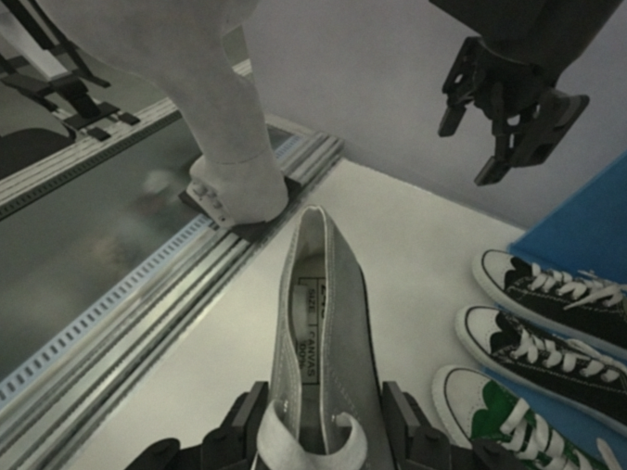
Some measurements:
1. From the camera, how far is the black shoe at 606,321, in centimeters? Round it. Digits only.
32
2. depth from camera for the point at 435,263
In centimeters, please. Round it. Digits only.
44
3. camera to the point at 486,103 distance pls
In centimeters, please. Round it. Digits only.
22
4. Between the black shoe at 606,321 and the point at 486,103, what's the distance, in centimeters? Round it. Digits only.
36
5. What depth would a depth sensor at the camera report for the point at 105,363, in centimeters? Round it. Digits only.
38
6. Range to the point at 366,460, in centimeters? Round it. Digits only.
11
